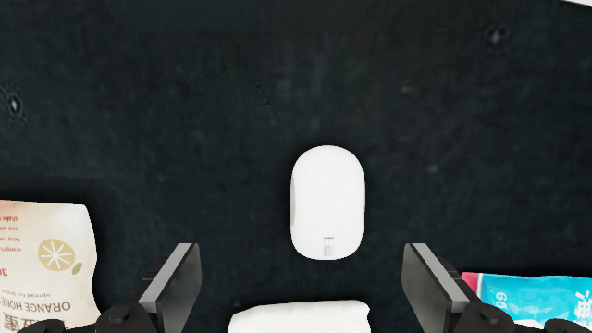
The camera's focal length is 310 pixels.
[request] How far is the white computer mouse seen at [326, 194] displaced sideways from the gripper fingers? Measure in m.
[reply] Should be 0.020 m to the right.
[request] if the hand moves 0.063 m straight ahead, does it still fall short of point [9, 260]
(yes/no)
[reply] yes
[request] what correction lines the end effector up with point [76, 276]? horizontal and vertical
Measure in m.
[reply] Go 0.193 m to the left and 0.091 m down.
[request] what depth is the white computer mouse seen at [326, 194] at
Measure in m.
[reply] About 0.236 m.
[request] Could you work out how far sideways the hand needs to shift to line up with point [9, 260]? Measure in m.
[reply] 0.238 m to the left, more or less.
